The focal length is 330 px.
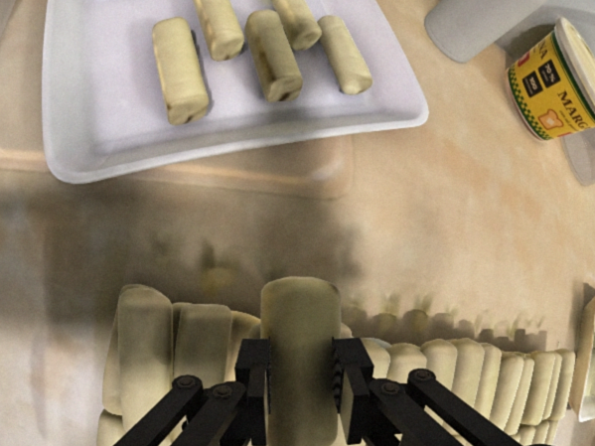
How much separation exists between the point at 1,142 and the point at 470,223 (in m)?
0.35

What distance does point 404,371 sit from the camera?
0.502 feet

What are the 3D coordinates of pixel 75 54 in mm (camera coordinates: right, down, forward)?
(-135, -104, 154)

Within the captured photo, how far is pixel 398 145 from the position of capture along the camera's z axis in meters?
0.24

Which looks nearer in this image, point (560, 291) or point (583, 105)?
point (583, 105)

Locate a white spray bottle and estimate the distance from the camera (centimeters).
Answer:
(479, 23), 23.9 centimeters

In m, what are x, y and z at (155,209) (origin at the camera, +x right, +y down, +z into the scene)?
(-0.077, -0.007, 0.170)

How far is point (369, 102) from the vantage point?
0.766ft

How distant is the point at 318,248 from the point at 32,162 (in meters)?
0.18

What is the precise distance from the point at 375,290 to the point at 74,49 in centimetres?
24.8

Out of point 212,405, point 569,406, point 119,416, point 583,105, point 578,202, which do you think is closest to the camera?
point 212,405

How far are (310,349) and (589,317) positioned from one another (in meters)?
0.43

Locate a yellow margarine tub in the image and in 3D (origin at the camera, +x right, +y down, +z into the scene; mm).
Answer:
[539,89], at (271, -144, 281)

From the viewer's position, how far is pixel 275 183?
0.20 m

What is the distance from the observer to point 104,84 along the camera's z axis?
0.17 meters

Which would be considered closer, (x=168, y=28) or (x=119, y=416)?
(x=119, y=416)

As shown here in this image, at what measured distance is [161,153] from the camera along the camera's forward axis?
152 mm

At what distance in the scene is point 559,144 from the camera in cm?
36.7

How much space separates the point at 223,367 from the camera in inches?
4.94
